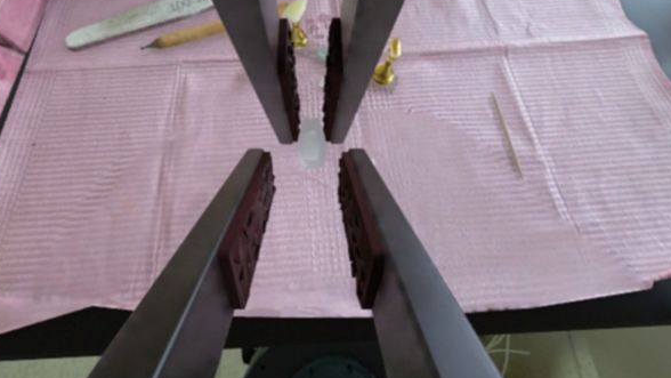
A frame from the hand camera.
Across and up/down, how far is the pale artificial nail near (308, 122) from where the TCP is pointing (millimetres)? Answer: 1 mm right and 12 mm up.
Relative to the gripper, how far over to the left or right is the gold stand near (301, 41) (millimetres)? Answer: 5 mm left.
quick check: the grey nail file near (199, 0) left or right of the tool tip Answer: Left.
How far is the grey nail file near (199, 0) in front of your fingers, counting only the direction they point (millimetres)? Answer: Roughly 140 mm.
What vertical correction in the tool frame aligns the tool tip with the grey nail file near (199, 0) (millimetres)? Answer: 70 mm up.
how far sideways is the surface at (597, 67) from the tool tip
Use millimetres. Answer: 208 mm right.
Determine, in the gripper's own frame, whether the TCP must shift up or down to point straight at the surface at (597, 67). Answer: Up.
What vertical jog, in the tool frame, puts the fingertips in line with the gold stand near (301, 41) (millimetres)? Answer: 42 mm up.
